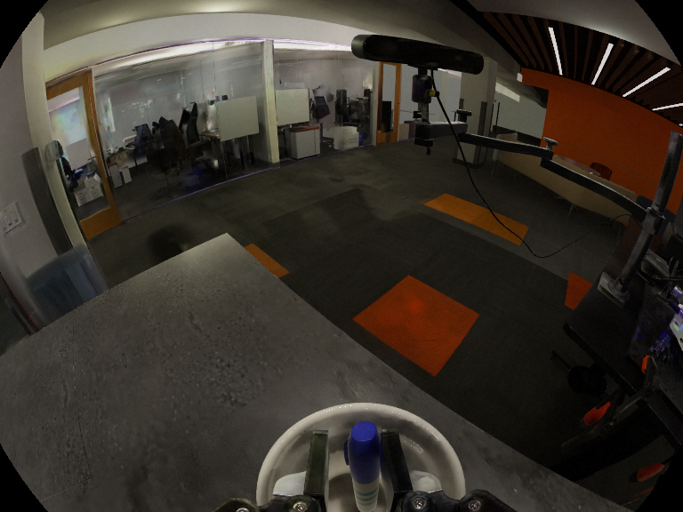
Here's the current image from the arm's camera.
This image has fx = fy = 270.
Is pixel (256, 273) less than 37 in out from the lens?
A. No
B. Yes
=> B
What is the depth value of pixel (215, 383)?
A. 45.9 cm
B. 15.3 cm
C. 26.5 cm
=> C
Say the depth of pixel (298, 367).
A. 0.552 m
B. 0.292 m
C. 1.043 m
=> B
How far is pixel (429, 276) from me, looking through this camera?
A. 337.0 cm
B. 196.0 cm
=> B
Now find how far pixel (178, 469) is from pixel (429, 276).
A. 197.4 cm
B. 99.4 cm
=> A
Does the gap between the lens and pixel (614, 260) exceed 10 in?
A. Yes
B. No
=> A
